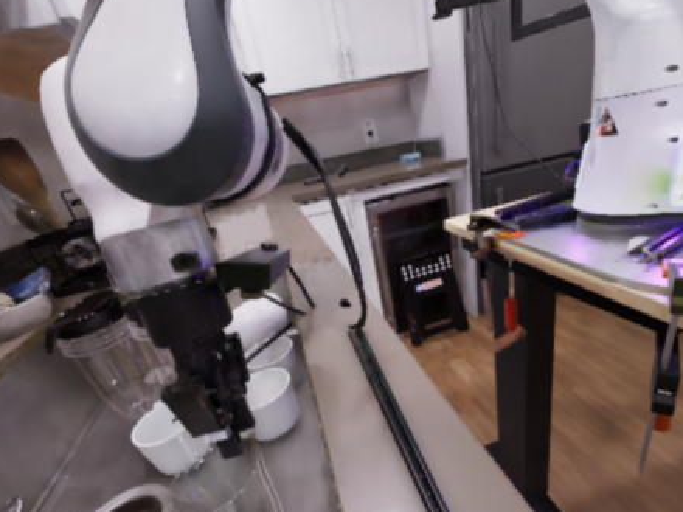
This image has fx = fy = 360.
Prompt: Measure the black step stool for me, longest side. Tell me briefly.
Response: Approximately 0.45 m.

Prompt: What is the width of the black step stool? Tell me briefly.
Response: About 0.32 m, judging by the image.

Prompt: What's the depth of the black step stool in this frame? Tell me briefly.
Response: It's roughly 1.91 m from the lens.

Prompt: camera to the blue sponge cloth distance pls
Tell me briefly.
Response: Depth: 0.58 m.

